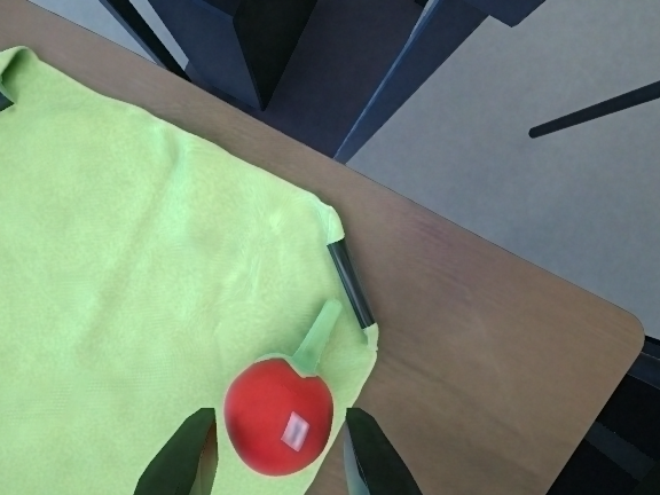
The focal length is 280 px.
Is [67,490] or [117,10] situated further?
[117,10]

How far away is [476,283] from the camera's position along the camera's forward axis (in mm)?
174

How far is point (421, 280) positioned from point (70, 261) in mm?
199

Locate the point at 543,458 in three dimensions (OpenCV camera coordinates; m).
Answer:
(0.126, 0.127, 0.192)

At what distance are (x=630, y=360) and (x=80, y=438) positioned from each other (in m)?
0.33

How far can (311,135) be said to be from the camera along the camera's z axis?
0.70m

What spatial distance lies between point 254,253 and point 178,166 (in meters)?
0.06

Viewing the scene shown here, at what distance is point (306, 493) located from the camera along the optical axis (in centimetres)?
17.7

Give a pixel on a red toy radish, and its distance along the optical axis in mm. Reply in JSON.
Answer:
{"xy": [262, 431], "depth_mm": 112}

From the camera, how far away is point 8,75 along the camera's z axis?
127 millimetres

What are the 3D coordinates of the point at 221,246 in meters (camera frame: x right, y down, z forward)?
(-0.061, -0.001, 0.152)

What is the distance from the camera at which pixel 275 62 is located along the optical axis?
584mm

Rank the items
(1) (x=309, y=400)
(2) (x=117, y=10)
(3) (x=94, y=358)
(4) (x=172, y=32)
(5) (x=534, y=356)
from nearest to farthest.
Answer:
(1) (x=309, y=400), (3) (x=94, y=358), (5) (x=534, y=356), (2) (x=117, y=10), (4) (x=172, y=32)

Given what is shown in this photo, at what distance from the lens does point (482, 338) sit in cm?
17.8

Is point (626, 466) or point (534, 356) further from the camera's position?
point (626, 466)

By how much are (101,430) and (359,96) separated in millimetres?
758

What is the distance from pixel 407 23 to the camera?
2.306ft

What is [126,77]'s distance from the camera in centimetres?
13.7
